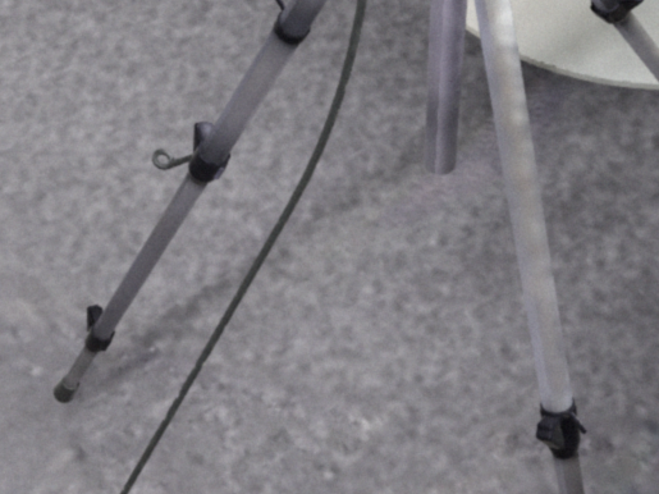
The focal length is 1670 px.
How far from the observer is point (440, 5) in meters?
1.09

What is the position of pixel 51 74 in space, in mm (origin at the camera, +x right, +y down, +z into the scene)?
(-336, -208, 2020)

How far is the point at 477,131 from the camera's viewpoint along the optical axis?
6.347 ft

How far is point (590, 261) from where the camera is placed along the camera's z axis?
5.998ft

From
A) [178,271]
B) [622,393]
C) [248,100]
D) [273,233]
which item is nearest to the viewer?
[273,233]

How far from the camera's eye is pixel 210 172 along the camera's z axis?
1.32m

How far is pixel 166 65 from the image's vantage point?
2017mm

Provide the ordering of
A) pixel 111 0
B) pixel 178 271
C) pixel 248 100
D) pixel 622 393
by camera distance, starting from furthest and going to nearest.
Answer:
pixel 111 0 → pixel 178 271 → pixel 622 393 → pixel 248 100

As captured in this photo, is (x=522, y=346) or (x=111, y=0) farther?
(x=111, y=0)

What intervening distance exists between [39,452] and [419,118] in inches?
23.06

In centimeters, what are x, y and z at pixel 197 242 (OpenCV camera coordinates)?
(-14.8, -0.5, 187.4)

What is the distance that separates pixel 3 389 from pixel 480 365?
0.51 m

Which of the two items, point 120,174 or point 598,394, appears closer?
point 598,394

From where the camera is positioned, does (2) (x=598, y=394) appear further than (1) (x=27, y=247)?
No

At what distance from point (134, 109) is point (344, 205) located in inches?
11.42

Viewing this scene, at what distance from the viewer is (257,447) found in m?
1.73

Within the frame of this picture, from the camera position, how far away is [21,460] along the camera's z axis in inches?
68.49

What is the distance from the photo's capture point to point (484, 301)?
1.81 m

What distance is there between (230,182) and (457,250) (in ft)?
0.90

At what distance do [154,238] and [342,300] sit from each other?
42.1 cm

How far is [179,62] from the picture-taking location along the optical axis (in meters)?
2.02

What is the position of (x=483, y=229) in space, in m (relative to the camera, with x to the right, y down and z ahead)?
(0.171, -0.019, 1.860)

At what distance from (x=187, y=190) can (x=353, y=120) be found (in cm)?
62.0
